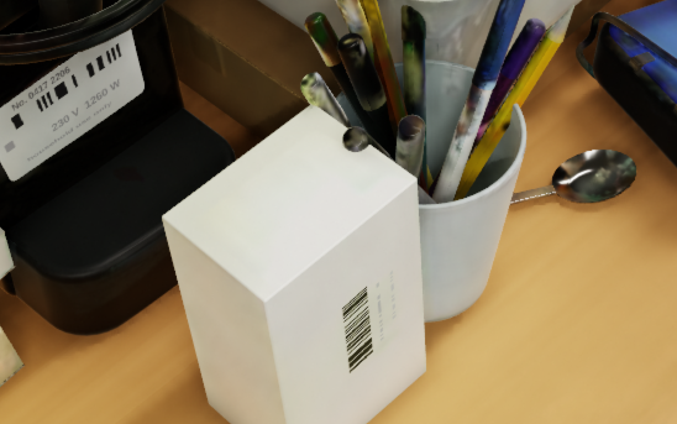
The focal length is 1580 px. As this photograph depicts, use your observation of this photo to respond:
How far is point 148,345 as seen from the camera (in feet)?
2.180

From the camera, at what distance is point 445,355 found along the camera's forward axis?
652mm

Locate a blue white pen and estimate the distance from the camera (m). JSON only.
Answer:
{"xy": [505, 15], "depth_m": 0.582}

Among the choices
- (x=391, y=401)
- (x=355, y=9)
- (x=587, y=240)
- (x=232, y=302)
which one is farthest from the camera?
(x=587, y=240)

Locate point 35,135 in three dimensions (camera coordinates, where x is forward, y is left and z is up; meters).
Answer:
(0.629, 0.120, 0.030)

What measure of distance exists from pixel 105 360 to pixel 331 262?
16.1 cm

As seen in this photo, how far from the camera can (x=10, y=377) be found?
658 mm

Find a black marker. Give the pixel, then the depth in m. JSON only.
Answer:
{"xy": [353, 52], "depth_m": 0.590}

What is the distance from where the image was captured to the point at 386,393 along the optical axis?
630 millimetres

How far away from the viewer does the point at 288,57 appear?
0.691 m

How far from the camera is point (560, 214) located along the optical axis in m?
0.694

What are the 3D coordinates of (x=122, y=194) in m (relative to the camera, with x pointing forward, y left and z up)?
(0.660, 0.090, 0.007)

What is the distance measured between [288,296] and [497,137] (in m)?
0.134

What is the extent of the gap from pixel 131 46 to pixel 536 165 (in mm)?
193

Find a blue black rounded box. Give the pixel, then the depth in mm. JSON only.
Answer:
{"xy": [668, 50], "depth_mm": 683}

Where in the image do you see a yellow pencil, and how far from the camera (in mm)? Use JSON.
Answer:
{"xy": [517, 93], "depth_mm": 610}

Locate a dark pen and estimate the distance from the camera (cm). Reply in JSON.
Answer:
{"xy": [415, 25], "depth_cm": 61.0}

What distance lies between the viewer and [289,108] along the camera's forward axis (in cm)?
68.9

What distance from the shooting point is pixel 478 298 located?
0.669 meters

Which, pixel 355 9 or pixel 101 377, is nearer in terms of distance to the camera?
pixel 355 9

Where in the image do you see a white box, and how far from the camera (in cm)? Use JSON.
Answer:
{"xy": [264, 266], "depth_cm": 53.1}

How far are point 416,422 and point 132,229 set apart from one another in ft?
0.458

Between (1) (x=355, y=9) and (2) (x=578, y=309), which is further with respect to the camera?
(2) (x=578, y=309)
